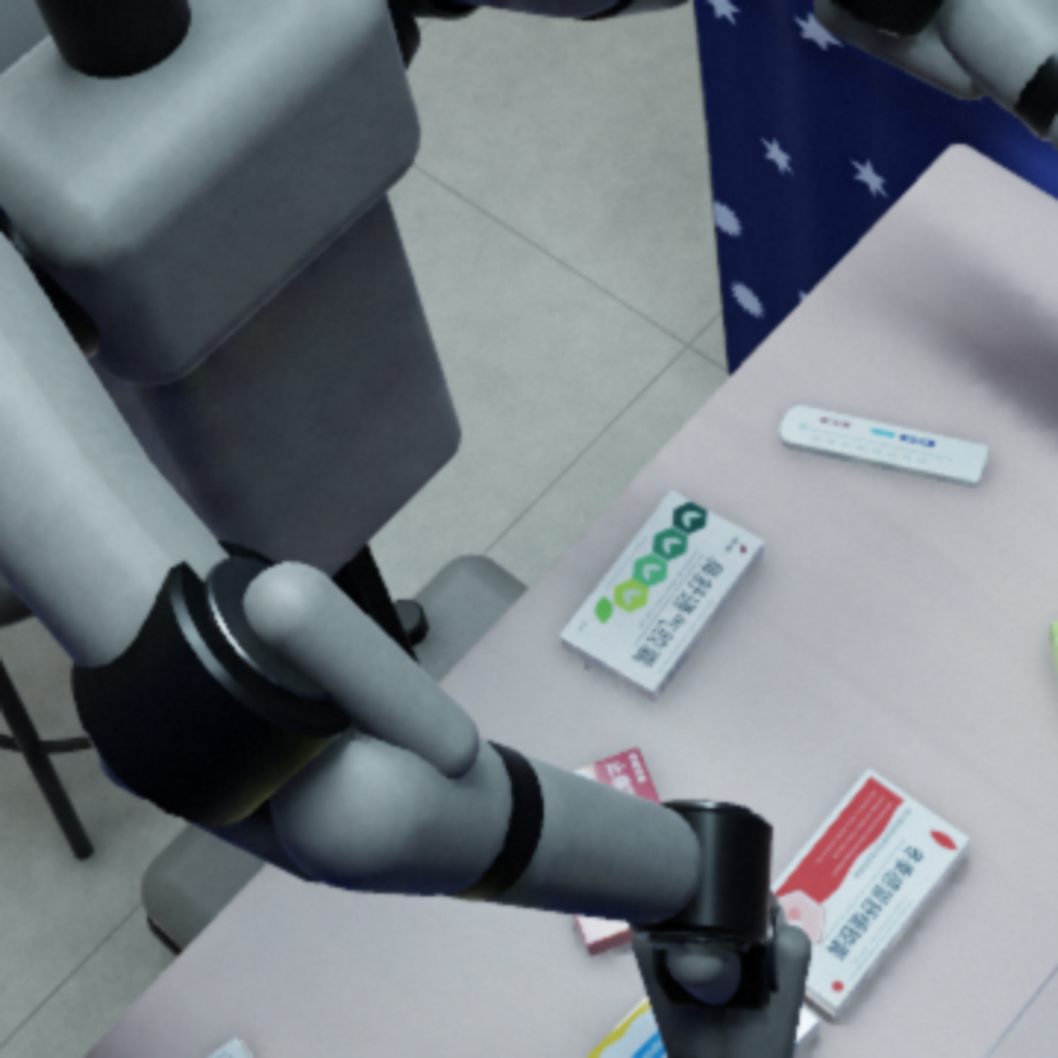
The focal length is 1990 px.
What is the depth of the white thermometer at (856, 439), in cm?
131.7
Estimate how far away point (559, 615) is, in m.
1.308
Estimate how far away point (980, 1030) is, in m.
1.146
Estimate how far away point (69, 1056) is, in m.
1.966
